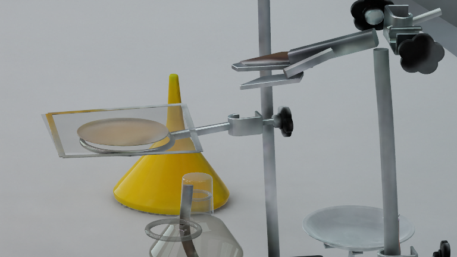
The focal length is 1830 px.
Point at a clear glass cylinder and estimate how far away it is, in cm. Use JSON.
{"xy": [197, 179], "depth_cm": 149.4}
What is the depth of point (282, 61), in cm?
116.7
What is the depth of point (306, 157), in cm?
190.6
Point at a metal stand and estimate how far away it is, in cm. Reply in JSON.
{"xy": [388, 16], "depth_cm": 116.5}
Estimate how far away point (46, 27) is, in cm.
240.6
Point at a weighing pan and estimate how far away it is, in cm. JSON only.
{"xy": [351, 235], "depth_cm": 142.4}
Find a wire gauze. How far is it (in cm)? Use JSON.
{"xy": [62, 129], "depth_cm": 143.3}
